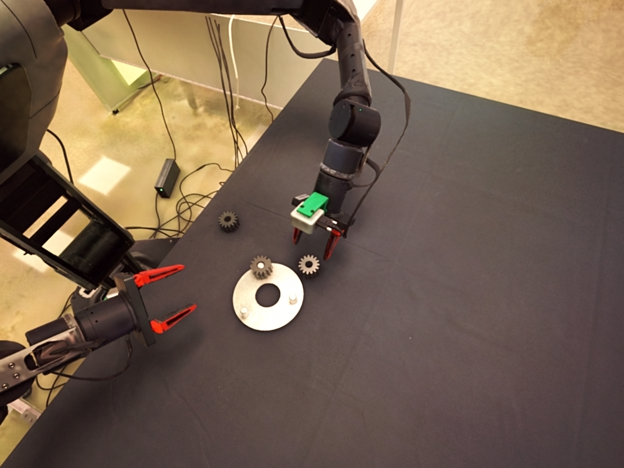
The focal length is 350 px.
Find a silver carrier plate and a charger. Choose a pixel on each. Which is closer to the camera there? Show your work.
Silver carrier plate: at (253, 318), depth ≈ 65.9 cm
Charger: at (171, 168), depth ≈ 198.8 cm
Depths: 65.9 < 198.8
Answer: silver carrier plate
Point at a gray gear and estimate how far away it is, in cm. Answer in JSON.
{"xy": [231, 224], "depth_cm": 75.2}
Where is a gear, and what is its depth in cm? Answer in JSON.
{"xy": [263, 274], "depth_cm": 68.8}
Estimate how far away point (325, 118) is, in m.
0.938
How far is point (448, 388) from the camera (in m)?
0.582
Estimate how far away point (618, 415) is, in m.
0.546
